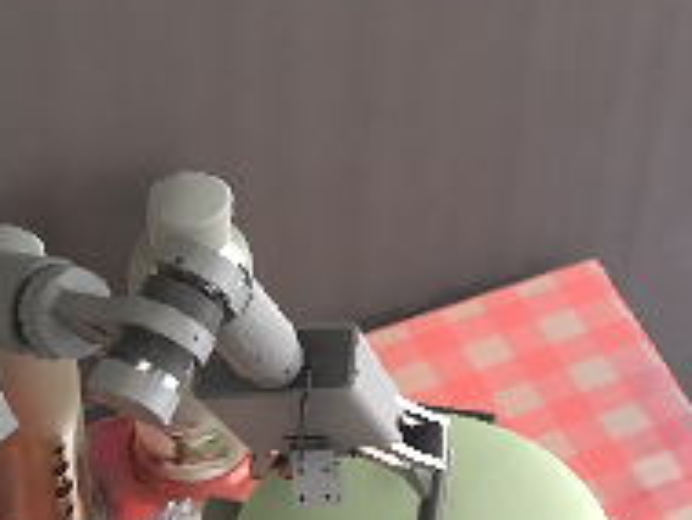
Q1. For this image, determine the depth of pixel x=111, y=422. [feet] Answer in a sentence.
A1. The range from the camera to pixel x=111, y=422 is 7.5 feet.

Q2. Tell me how far into the scene pixel x=239, y=397 sits, measured from the camera. [feet] Answer in a sentence.
A2. From the viewpoint of this photo, pixel x=239, y=397 is 4.9 feet away.

Q3. distance camera pixel x=287, y=192
[feet] Answer in a sentence.
A3. The range from the camera to pixel x=287, y=192 is 7.2 feet.

Q4. Tell me how far it is between pixel x=540, y=364 and pixel x=228, y=481. [feet] Answer in a sentence.
A4. Pixel x=540, y=364 and pixel x=228, y=481 are 1.0 feet apart.

